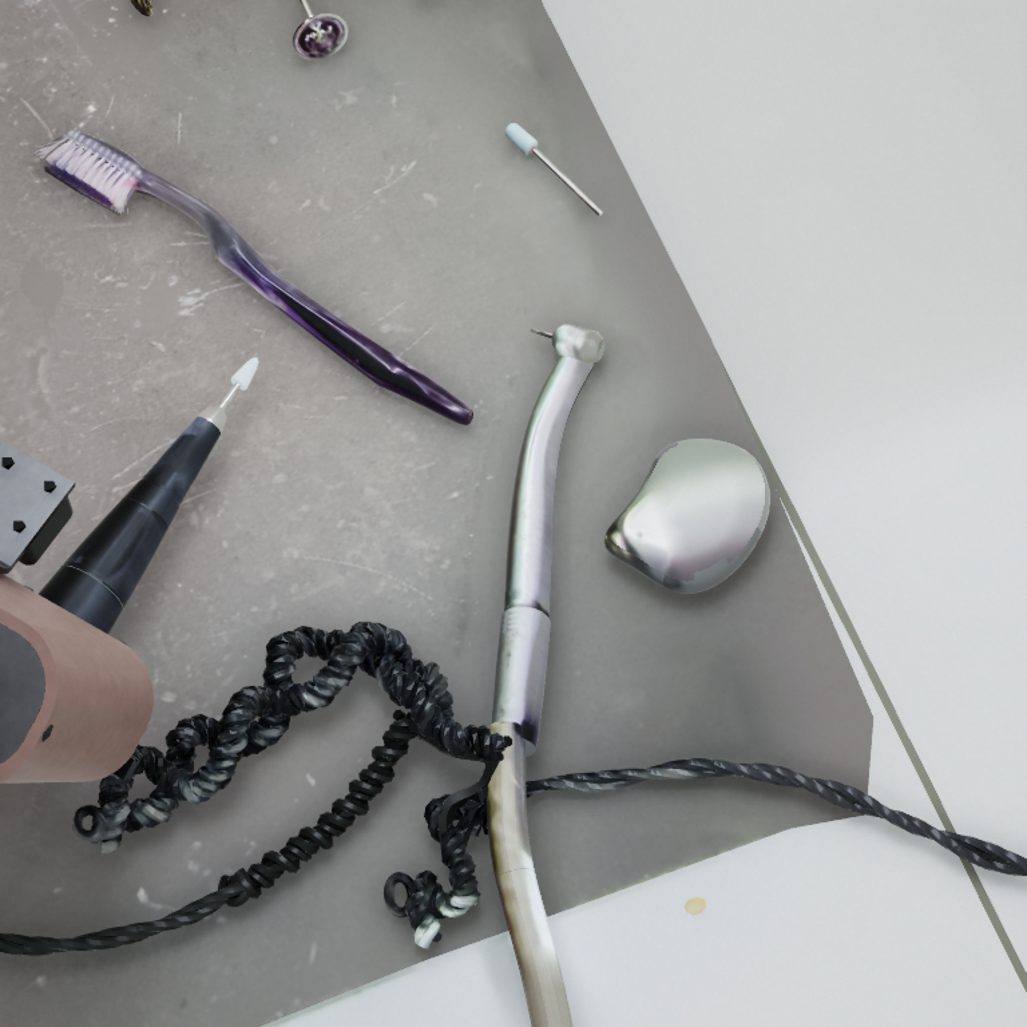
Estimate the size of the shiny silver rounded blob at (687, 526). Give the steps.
Physical span ≈ 5.6 cm
Edges: (652, 580), (741, 448)
Span in pixels = √((741 − 652)² + (580 − 448)²) = 159 px
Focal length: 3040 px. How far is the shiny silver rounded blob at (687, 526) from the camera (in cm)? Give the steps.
Distance = focal length × physical span ÷ span in pixels = 3040 × 5.6 ÷ 159 = 107.1 cm
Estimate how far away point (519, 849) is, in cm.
98.9
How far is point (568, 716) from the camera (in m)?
1.028
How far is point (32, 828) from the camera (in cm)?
102.2
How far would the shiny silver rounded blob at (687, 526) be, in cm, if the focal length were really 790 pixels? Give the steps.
Distance = focal length × physical span ÷ span in pixels = 790 × 5.6 ÷ 159 = 27.8 cm
